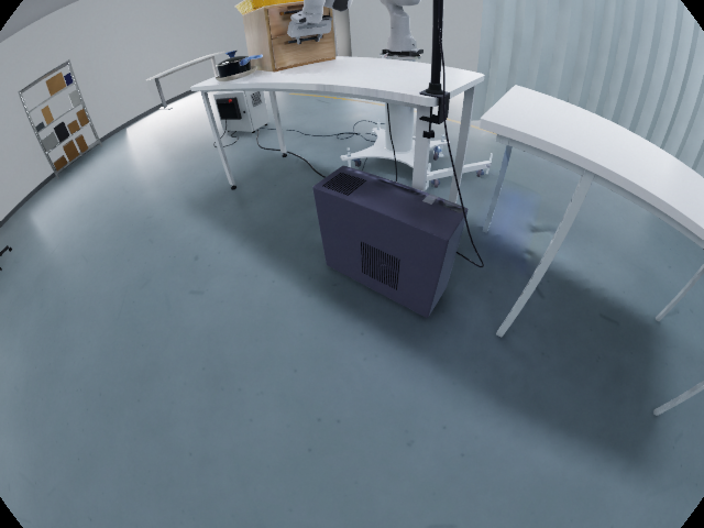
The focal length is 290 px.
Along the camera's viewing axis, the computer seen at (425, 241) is 82.0 centimetres out.
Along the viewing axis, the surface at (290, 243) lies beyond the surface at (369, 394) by 50.6 centimetres.
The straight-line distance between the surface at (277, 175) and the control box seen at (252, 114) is 101.5 centimetres.
